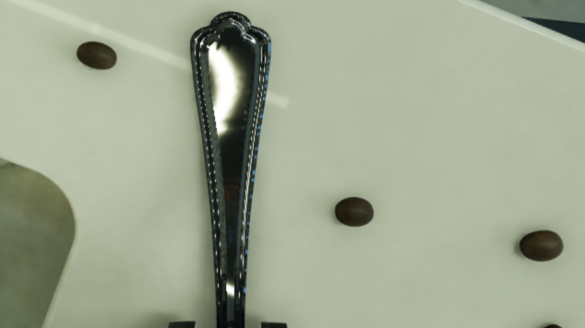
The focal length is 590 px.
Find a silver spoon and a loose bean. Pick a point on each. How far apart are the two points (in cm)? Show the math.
Silver spoon: pixel (223, 80), depth ≈ 15.2 cm
Loose bean: pixel (87, 53), depth ≈ 14.9 cm
Difference across the image ≈ 3.5 cm
Depth difference = 15.2 − 14.9 = 0.3 cm
Straight-line distance = √(difference across the image² + depth difference²) = √(3.5² + 0.3²) = 3.5 cm
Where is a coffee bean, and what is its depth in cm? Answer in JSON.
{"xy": [541, 243], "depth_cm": 15.7}
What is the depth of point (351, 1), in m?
0.15
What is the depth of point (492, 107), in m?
0.16
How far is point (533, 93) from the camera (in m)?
0.15
